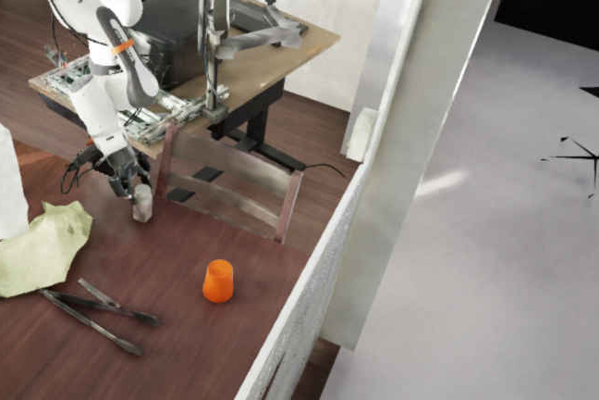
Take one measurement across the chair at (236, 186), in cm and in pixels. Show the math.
Real size ~ 41.9 cm
Edges: (160, 158), (292, 208)
Size in pixels = sqrt((292 - 160)**2 + (208 - 158)**2) = 141 px
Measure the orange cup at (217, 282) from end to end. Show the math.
Real size ~ 10.6 cm
Edges: (217, 260), (217, 302)
Size in pixels = 302 - 260 = 42 px
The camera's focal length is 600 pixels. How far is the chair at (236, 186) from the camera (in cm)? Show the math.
Depth = focal length * real size / size in pixels = 600 * 41.9 / 141 = 178.3 cm
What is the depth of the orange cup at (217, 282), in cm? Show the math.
Depth = focal length * real size / size in pixels = 600 * 10.6 / 42 = 151.4 cm
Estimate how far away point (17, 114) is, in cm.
324.5
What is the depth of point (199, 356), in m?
1.37
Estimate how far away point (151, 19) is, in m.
2.12
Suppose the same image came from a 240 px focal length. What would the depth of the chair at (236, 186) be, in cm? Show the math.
Depth = focal length * real size / size in pixels = 240 * 41.9 / 141 = 71.3 cm
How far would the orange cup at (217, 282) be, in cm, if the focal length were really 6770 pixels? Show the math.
Depth = focal length * real size / size in pixels = 6770 * 10.6 / 42 = 1708.6 cm
